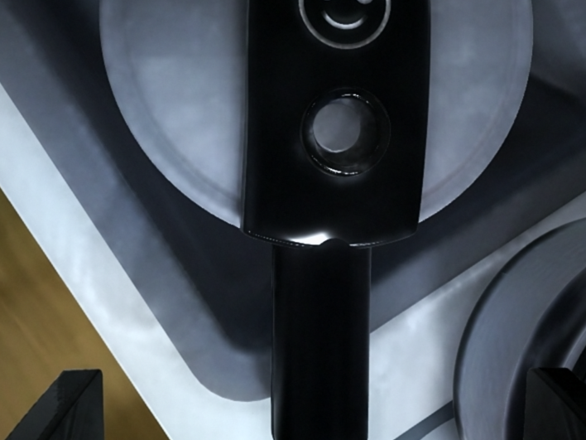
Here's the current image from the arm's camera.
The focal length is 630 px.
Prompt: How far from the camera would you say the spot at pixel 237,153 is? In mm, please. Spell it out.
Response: One hundred seventy-seven millimetres.

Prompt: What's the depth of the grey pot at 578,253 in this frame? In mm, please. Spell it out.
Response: One hundred ninety-six millimetres.

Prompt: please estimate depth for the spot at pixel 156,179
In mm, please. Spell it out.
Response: Two hundred fifty-six millimetres.

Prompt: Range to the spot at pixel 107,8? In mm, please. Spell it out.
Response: One hundred seventy-two millimetres.

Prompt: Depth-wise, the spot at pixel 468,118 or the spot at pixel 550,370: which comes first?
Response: The spot at pixel 550,370.

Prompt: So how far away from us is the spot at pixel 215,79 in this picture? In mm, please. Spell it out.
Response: One hundred seventy-three millimetres.

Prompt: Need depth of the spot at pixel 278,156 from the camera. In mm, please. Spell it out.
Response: One hundred sixty-nine millimetres.

